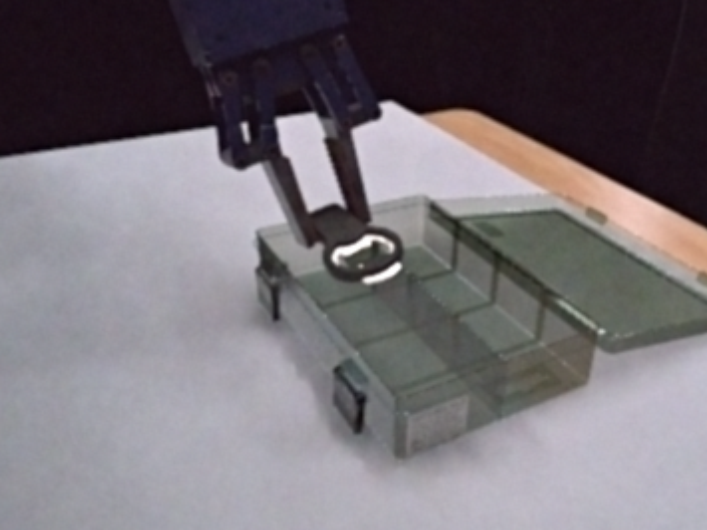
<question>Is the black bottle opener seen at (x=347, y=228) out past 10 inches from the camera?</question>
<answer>Yep.</answer>
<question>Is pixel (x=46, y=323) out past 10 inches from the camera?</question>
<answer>Yep.</answer>
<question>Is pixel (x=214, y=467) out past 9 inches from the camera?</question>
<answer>Yep.</answer>
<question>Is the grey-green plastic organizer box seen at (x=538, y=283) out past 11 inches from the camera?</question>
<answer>Yep.</answer>
